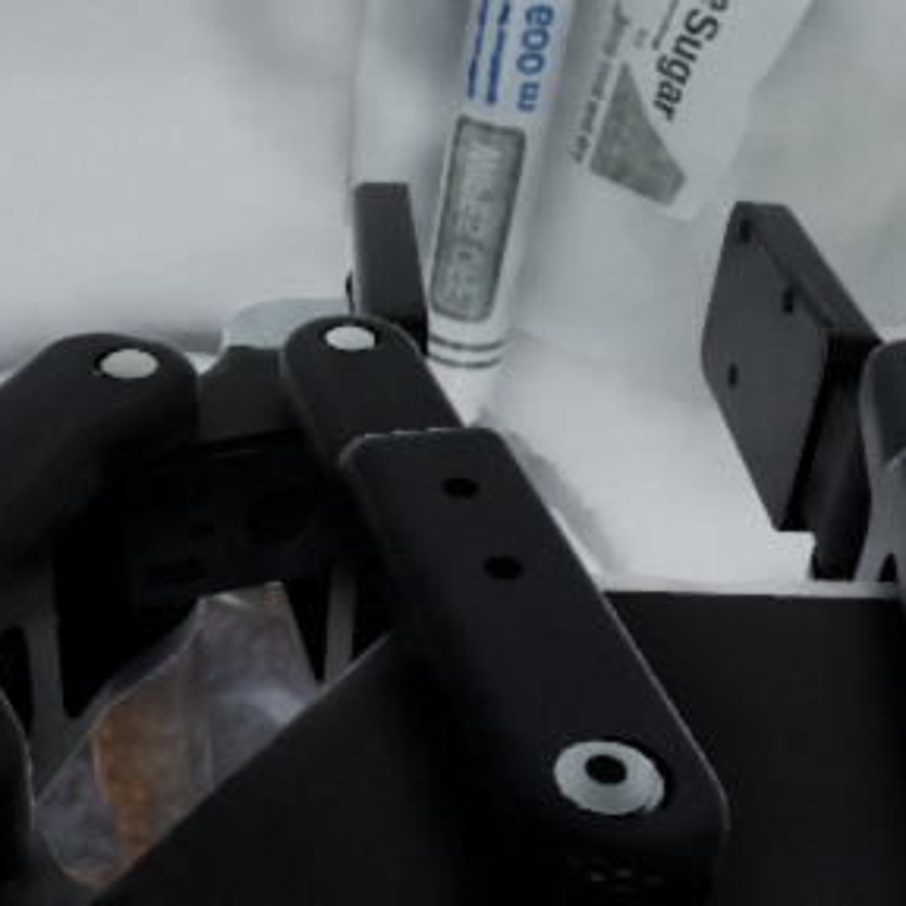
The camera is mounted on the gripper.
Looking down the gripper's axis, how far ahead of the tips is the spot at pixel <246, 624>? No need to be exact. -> Estimated 4 cm.
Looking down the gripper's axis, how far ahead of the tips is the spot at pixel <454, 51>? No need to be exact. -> Estimated 7 cm.
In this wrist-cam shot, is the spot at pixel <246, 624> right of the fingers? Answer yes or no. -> No.
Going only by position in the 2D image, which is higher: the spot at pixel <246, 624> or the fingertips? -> The fingertips are higher in the 2D image.
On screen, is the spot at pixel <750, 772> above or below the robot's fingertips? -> In the shot, the spot at pixel <750, 772> is below the robot's fingertips.
